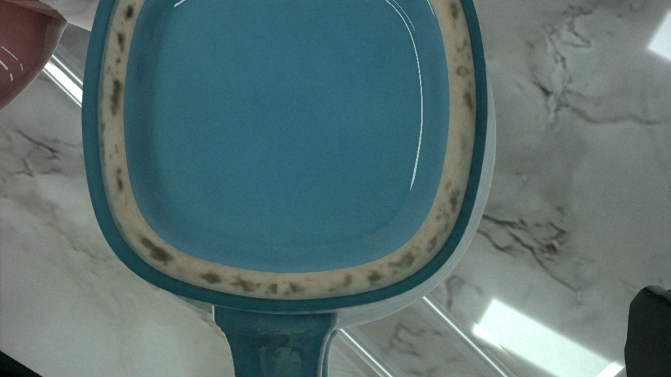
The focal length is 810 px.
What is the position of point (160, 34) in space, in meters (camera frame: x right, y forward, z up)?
(-0.024, 0.109, 0.021)

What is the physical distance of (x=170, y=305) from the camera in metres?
0.24

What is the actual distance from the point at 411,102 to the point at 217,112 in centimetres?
2.6

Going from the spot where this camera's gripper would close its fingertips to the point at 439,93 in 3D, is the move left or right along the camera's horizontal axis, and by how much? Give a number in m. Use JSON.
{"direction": "right", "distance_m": 0.018}

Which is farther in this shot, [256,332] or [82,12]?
[82,12]

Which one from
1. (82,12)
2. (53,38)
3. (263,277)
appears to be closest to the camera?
(263,277)

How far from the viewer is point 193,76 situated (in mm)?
110

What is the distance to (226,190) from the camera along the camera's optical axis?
109 millimetres

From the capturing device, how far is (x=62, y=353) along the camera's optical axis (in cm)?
24.4

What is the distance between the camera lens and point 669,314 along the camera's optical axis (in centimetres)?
9.5

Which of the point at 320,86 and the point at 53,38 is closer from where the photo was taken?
the point at 320,86

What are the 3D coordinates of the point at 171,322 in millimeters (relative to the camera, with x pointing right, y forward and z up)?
(-48, 237, -39)

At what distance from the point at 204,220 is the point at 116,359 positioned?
0.15 meters

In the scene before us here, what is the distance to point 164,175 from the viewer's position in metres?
0.11

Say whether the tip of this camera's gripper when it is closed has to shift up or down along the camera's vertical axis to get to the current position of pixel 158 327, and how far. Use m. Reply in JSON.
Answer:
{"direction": "down", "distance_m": 0.031}

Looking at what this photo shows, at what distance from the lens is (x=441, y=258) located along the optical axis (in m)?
0.11

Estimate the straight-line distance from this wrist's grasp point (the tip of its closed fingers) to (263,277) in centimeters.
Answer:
0.8

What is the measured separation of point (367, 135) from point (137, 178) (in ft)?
0.10

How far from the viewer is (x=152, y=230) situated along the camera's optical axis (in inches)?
4.19

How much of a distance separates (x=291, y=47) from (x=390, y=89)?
0.048 feet

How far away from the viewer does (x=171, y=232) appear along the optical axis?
0.11 m

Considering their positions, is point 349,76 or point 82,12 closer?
point 349,76

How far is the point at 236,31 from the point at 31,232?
156mm

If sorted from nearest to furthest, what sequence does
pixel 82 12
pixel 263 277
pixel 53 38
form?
pixel 263 277
pixel 82 12
pixel 53 38

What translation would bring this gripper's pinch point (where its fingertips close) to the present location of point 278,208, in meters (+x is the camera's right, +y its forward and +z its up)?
(-0.004, 0.009, 0.008)

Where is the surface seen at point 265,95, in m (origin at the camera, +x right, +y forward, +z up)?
(-0.010, 0.110, 0.013)
